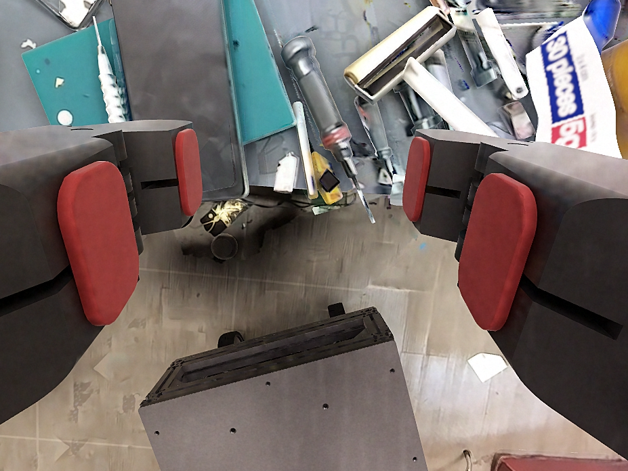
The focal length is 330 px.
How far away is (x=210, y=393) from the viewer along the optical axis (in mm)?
632

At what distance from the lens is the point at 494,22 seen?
0.742 ft

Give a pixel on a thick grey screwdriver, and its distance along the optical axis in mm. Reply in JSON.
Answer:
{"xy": [298, 61], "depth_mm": 231}

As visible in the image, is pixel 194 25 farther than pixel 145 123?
Yes

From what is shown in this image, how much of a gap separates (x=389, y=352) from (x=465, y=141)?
1.902 ft

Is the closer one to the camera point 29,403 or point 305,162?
point 29,403

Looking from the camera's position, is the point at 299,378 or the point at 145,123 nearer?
the point at 145,123

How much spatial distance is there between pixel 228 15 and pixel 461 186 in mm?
204

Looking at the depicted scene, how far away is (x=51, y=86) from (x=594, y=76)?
1.224ft

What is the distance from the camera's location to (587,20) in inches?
9.48

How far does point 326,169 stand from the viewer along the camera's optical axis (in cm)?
23.8

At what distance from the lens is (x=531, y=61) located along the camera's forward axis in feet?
0.792

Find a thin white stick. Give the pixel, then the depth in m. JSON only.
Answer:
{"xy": [301, 128], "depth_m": 0.248}

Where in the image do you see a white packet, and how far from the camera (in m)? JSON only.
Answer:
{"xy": [569, 84], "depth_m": 0.236}

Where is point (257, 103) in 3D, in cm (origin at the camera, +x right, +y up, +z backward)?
(-4.0, 9.4, -23.6)

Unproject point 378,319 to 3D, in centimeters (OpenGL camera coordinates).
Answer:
(14.3, -18.5, -73.5)

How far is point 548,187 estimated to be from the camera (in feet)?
0.202

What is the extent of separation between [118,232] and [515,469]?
4.816 feet

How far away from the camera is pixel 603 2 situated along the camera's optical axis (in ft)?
0.766

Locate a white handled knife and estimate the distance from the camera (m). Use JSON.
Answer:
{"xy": [509, 77], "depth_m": 0.236}

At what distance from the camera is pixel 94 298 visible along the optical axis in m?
0.066
